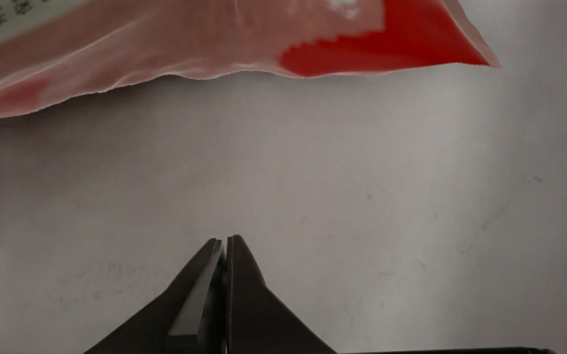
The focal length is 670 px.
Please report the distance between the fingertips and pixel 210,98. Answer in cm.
about 8.2 centimeters
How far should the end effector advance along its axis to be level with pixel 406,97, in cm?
about 8.1 centimeters
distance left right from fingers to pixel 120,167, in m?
0.036 meters left
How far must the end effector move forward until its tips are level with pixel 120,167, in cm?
about 5.3 centimeters
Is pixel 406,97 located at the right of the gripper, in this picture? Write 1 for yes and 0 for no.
1
